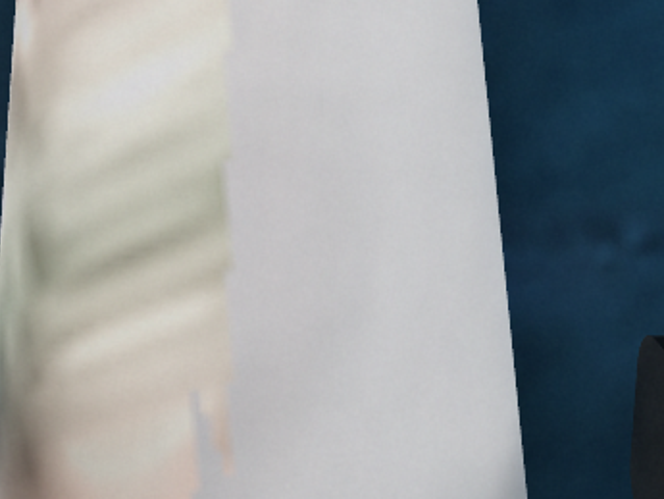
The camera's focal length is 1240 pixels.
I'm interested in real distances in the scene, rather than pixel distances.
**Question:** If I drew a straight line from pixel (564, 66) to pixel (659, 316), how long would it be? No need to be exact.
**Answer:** Best guess: 4 cm.

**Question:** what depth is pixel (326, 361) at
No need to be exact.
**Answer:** 12 cm.

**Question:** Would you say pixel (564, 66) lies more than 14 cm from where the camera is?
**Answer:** Yes.

